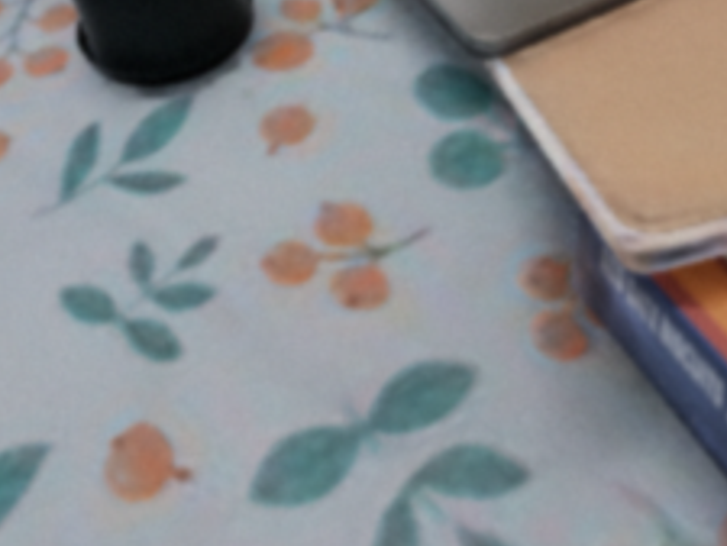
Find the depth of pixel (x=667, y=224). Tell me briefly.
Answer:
About 22.8 cm.
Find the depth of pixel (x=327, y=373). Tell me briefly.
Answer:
About 29.6 cm.
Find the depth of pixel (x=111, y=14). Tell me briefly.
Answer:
About 36.0 cm.
